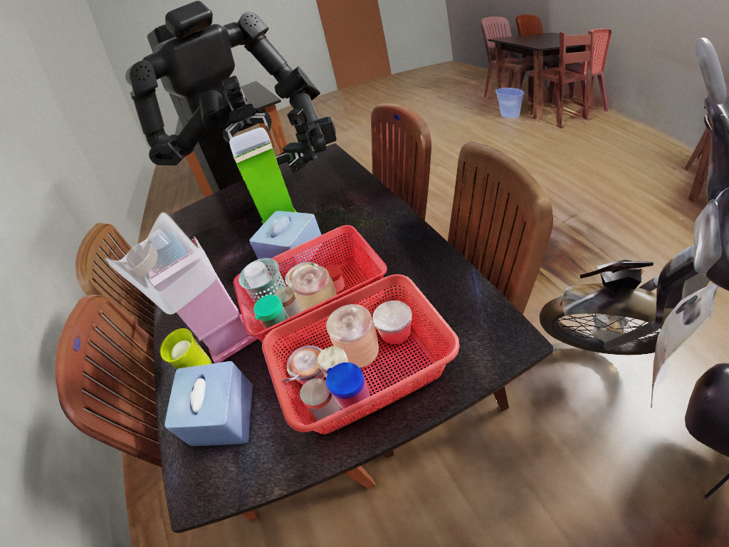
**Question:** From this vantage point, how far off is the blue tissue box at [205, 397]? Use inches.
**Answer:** 23.1

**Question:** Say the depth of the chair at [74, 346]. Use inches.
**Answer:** 24.1

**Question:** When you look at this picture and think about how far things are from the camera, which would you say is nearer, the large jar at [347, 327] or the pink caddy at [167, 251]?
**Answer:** pink caddy

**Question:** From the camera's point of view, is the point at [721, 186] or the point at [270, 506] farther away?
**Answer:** point at [270, 506]

